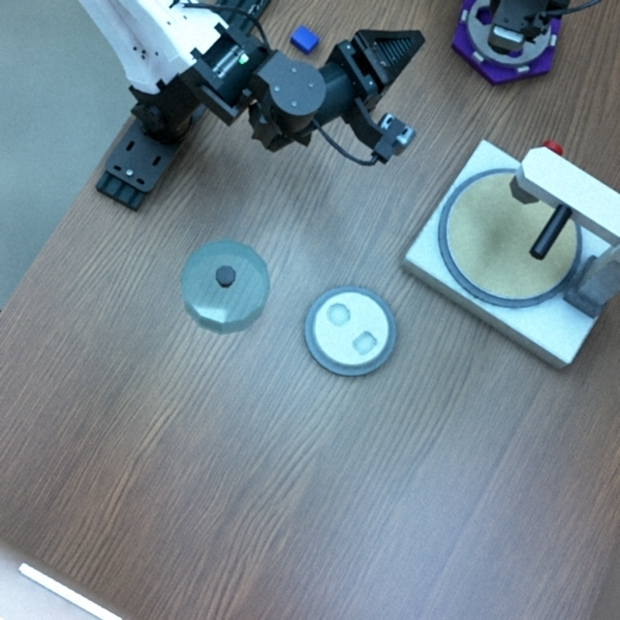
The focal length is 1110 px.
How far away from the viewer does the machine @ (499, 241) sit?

4.7 feet

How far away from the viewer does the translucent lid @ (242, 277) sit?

4.6 feet

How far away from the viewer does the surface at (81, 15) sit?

7.6 feet

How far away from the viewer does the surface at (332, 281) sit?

4.8 feet

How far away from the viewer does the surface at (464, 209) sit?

4.7 feet

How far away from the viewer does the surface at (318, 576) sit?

4.5 feet

